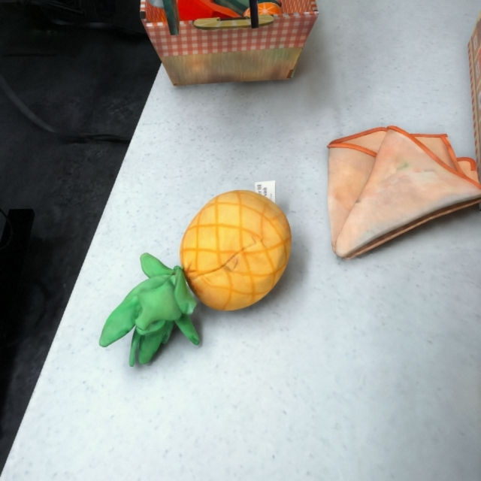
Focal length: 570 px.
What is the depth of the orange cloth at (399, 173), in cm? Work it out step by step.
True size ≈ 14.0 cm
Opposite edges: (327, 206), (453, 150)
Size in the image = √((453 − 327)² + (206 − 150)²) = 138 px
Distance from the camera = focal length × true size / size in the image = 570 × 14.0 / 138 = 57.8 cm
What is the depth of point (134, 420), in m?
0.424
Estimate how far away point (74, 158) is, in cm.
183.6
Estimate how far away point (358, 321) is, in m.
0.476
